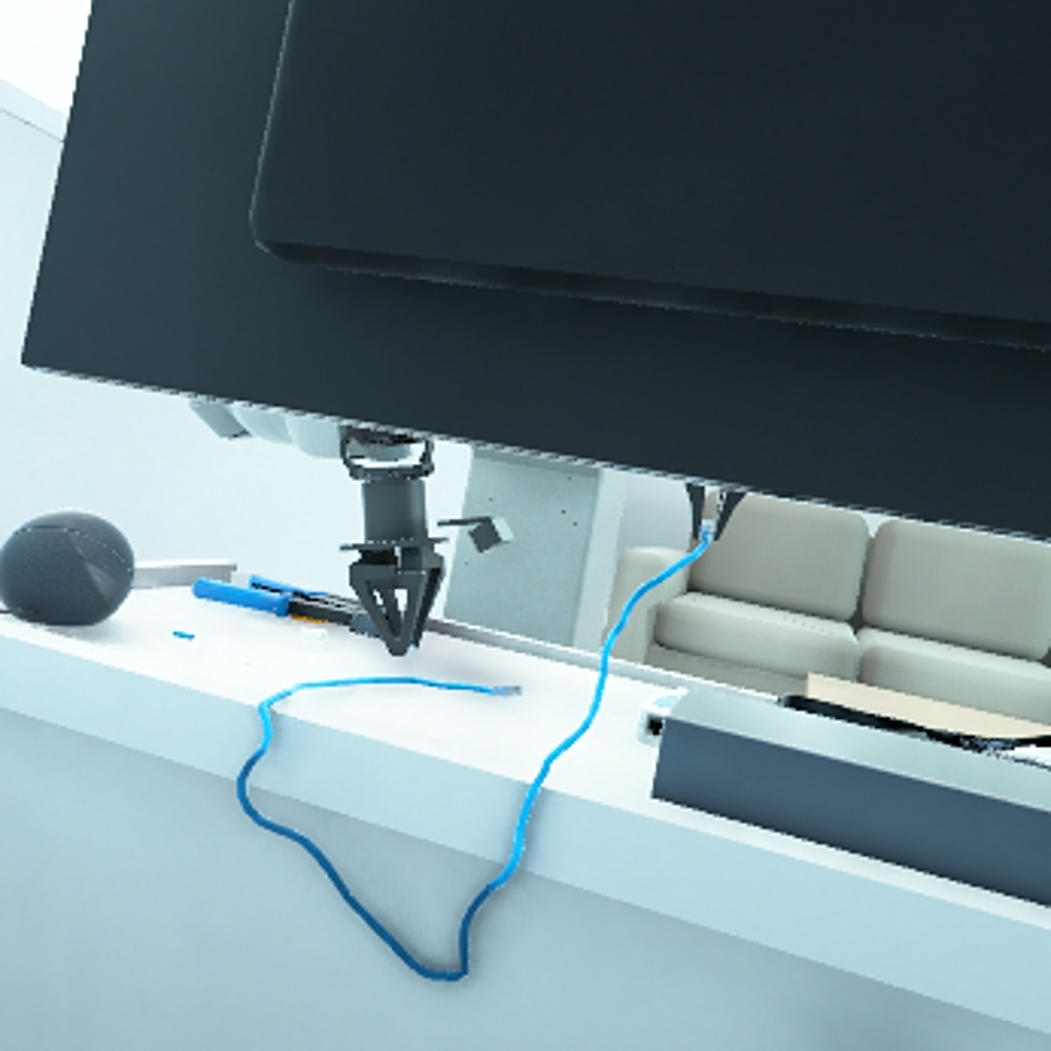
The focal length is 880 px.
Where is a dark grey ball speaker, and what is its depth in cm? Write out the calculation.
Location: (47, 557)
Edges: (65, 510), (65, 624)
Size in pixels = 624 - 510 = 114 px
True size ≈ 8.8 cm
Depth = focal length · true size / size in pixels = 880 · 8.8 / 114 = 67.9 cm
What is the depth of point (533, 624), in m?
1.131
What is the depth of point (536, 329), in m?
0.394
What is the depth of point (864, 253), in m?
0.323
